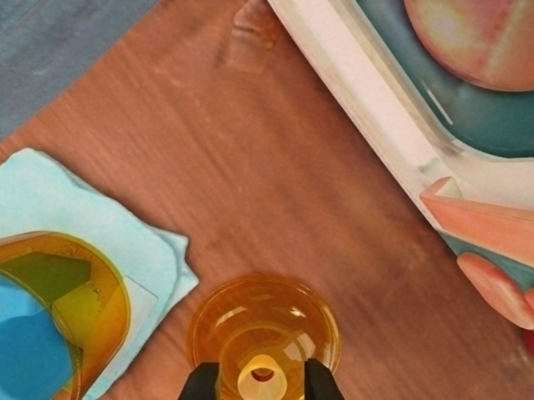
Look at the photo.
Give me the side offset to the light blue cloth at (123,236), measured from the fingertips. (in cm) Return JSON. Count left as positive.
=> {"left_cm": 7.2}
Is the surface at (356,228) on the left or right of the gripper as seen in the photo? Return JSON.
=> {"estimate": "right"}
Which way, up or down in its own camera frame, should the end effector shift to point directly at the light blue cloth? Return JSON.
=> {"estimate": "up"}
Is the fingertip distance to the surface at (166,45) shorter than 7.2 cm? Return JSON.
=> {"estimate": false}
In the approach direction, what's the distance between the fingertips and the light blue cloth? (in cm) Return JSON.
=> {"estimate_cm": 1.4}
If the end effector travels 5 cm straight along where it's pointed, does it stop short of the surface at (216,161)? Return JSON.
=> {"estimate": false}
